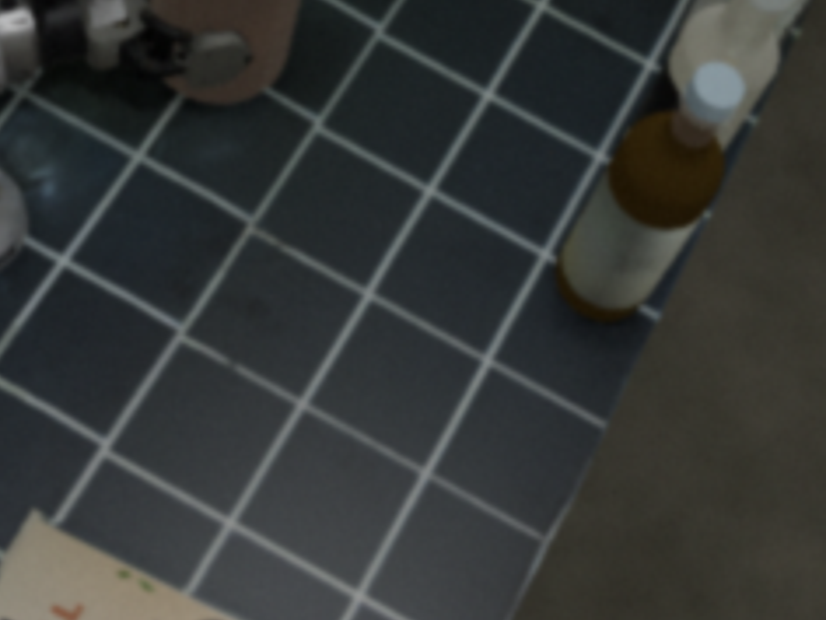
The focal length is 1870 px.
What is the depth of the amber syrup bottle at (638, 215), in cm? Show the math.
True size ≈ 6.9 cm
Edges: (595, 190), (682, 242)
Size in pixels = √((682 − 595)² + (242 − 190)²) = 101 px
Distance from the camera = focal length × true size ÷ size in pixels = 1870 × 6.9 ÷ 101 = 127.8 cm
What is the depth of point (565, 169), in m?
1.441
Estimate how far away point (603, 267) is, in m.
1.311
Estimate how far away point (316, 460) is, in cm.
128.8
